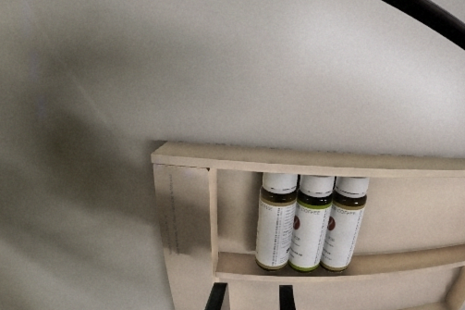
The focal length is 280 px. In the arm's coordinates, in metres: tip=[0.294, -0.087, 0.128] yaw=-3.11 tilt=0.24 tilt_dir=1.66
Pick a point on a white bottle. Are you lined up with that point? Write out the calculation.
White bottle: at (275, 227)
Spot straight below the gripper: (256, 225)
Error right in the image ≈ 0.013 m
Error up in the image ≈ 0.017 m
Image right, in the arm's axes = (cos(yaw), sin(yaw)) = (cos(-3.11), sin(-3.11)) = (-1.000, -0.032)
Image up, in the arm's axes = (-sin(yaw), cos(yaw)) = (0.032, -1.000)
Move = error right × image right + error up × image up = 0.013 × (-1.000, -0.032) + 0.017 × (0.032, -1.000) = (-0.012, -0.017) m
Target = tip + move = (0.294, -0.087) + (-0.012, -0.017) = (0.282, -0.104) m
Length of the move = √((-0.012)² + (-0.017)²) = 0.021 m
Lined up (within 0.02 m)? 0.021 ≥ 0.02, so no
